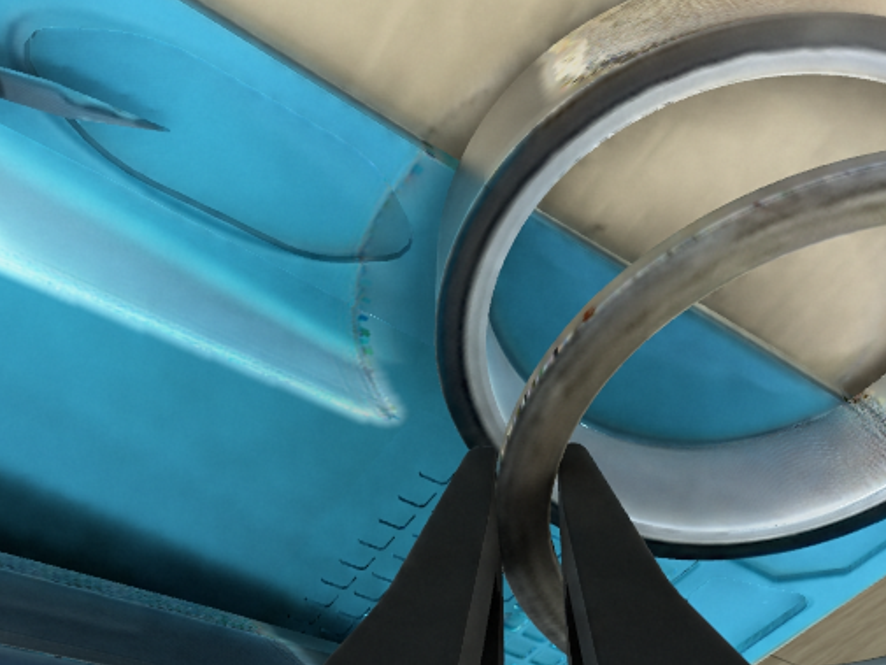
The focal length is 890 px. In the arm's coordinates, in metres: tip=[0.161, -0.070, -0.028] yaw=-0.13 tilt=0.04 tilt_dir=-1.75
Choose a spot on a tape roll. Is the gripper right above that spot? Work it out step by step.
Tape roll: pixel (623, 86)
Going straight down, the gripper lands at: (522, 283)
Error right in the picture ≈ 0.014 m
Error up in the picture ≈ 0.041 m
Picture right, in the arm's axes = (cos(yaw), sin(yaw)) = (cos(-0.13), sin(-0.13)) = (0.992, -0.130)
Picture up, in the arm's axes = (-sin(yaw), cos(yaw)) = (0.130, 0.992)
Move = error right × picture right + error up × picture up = 0.014 × (0.992, -0.130) + 0.041 × (0.130, 0.992) = (0.019, 0.039) m
Goal = tip + move = (0.161, -0.070) + (0.019, 0.039) = (0.180, -0.031) m
Length of the move = √(0.019² + 0.039²) = 0.043 m
Lined up (within 0.02 m)? 0.043 ≥ 0.02, so no
